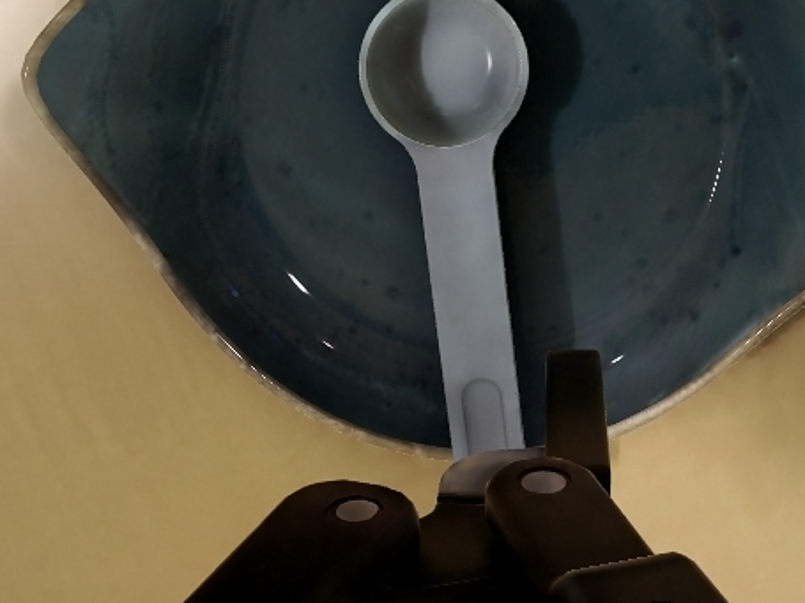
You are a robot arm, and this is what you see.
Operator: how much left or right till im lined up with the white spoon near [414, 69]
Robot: left by 6.9 centimetres
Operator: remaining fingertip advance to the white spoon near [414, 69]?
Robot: 15.9 centimetres
